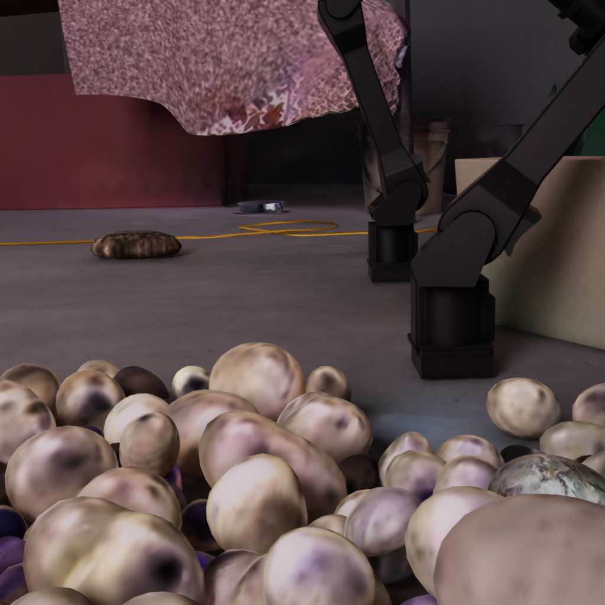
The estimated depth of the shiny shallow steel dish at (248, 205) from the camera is 2.25 meters.
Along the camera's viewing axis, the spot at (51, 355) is 0.78 meters out.
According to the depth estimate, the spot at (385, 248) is 1.12 meters from the camera.
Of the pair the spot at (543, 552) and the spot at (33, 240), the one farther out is the spot at (33, 240).
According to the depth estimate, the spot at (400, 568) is 0.35 meters from the camera.
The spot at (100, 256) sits 1.41 meters from the camera.
